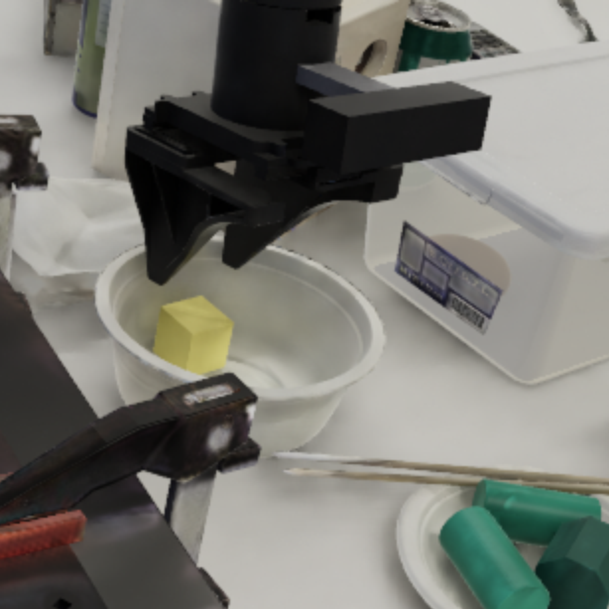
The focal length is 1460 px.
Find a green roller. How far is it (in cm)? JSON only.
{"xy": [494, 586], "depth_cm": 67.6}
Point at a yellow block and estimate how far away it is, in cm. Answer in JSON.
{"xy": [185, 340], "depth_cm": 78.6}
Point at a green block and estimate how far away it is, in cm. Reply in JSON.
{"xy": [574, 562], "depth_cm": 68.0}
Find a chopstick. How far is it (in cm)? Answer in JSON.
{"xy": [469, 471], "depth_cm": 75.5}
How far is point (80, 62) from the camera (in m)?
1.033
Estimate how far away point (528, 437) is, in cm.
82.9
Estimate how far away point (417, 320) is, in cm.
90.9
